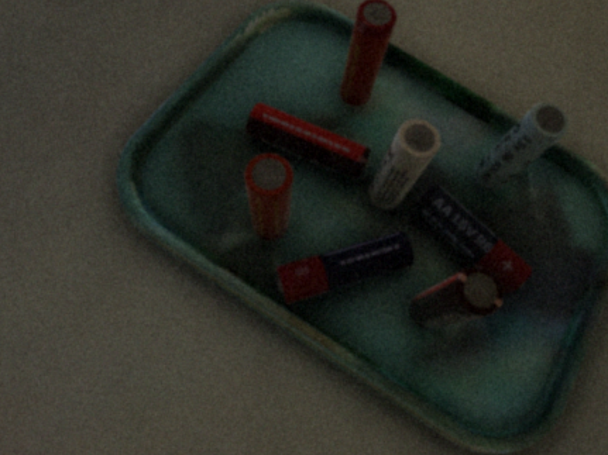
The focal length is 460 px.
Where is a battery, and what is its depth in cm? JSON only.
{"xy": [454, 303], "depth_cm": 12.7}
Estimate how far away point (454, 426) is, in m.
0.150
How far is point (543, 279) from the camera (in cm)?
17.9
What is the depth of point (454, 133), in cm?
19.8
